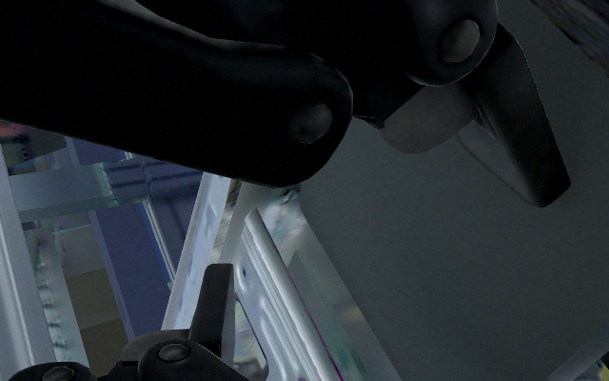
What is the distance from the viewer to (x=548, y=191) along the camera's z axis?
0.098 m

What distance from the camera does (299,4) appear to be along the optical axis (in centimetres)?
7.0

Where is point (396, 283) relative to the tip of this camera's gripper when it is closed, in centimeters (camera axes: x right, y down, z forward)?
(0.0, 0.5, 1.3)

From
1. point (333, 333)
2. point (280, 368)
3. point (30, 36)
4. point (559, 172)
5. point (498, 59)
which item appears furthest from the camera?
point (333, 333)

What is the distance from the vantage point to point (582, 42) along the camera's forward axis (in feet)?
0.293

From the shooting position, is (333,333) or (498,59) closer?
(498,59)

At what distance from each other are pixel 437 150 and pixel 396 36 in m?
0.071

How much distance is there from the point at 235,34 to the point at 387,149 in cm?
9.1

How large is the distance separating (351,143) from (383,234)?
0.026m

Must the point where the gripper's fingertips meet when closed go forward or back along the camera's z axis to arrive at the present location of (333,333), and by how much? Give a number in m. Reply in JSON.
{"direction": "forward", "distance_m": 0.094}

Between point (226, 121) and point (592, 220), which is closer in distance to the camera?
point (226, 121)

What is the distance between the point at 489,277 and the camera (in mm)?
134

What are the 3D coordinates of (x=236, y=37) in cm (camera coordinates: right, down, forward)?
(-0.7, -1.6, 6.8)

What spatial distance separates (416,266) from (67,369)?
0.091 m

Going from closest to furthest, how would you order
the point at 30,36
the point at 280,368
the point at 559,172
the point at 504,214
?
the point at 30,36 → the point at 559,172 → the point at 504,214 → the point at 280,368

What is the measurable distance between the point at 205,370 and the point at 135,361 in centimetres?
2.0

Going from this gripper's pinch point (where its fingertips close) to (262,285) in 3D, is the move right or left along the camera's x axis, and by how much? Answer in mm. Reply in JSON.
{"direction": "left", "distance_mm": 41}

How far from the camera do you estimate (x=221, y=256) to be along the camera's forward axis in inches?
11.09

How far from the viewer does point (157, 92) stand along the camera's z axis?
5.5 centimetres

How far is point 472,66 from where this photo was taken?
0.072 meters

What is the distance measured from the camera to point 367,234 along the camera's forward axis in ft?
0.623

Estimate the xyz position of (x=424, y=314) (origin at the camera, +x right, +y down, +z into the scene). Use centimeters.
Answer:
(3.2, 3.3, 17.3)

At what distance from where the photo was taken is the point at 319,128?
65 millimetres

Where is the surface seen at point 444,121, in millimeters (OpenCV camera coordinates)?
(18, -9, 84)

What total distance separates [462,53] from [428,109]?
13mm

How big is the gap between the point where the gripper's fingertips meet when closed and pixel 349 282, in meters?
0.054
